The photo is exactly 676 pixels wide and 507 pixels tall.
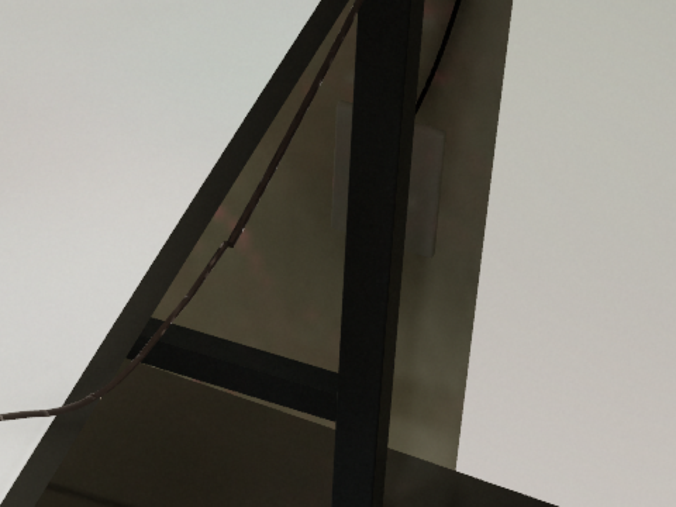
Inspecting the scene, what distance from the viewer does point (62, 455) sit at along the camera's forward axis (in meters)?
0.674

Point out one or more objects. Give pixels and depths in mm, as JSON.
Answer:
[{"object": "dark brown cable", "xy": [10, 414], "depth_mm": 601}]

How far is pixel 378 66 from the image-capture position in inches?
46.69

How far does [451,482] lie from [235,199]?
0.969 feet

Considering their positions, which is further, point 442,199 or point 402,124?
point 442,199

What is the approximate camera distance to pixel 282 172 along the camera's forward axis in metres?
1.451

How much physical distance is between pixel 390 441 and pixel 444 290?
0.190 m

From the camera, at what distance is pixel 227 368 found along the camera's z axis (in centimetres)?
143.4

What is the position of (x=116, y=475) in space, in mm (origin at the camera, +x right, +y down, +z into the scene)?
(-176, 176, 1581)

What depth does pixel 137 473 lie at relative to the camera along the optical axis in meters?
1.583

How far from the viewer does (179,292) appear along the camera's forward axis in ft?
5.204

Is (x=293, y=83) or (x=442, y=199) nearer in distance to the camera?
(x=293, y=83)

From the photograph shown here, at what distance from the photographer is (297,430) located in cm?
162.1

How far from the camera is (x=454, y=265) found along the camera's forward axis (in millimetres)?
1444

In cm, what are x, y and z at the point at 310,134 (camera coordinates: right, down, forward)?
(-1.9, -8.4, 141.4)

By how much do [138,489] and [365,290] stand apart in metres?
0.347

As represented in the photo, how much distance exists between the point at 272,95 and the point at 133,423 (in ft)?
2.830

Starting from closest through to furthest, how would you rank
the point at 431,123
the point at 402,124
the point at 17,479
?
1. the point at 17,479
2. the point at 402,124
3. the point at 431,123
